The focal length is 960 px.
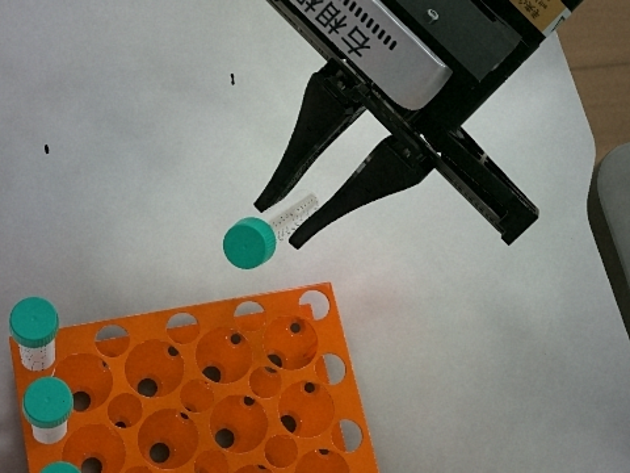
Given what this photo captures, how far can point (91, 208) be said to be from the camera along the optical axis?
57.4 cm

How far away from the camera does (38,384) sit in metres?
0.416

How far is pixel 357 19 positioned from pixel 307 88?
0.252 ft

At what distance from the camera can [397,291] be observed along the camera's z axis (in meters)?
0.602

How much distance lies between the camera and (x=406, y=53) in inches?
13.83

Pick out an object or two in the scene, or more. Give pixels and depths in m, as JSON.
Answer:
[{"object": "orange test tube rack", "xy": [131, 446], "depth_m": 0.477}]

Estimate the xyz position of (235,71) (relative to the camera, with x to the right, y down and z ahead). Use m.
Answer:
(-0.052, -0.107, 0.629)

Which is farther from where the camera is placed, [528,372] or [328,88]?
[528,372]

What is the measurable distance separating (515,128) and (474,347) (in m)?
0.164

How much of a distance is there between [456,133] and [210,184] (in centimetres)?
20.7

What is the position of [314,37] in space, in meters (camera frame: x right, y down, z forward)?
(0.000, -0.092, 0.444)

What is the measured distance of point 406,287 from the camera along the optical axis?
604 millimetres

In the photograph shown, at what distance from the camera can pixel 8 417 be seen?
523 mm

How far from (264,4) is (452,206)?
18.6 cm

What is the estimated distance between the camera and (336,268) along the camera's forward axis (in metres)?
0.597

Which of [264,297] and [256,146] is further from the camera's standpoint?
[256,146]

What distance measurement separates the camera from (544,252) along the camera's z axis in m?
0.636

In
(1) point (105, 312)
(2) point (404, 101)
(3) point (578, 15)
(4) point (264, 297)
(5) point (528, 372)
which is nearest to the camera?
(2) point (404, 101)
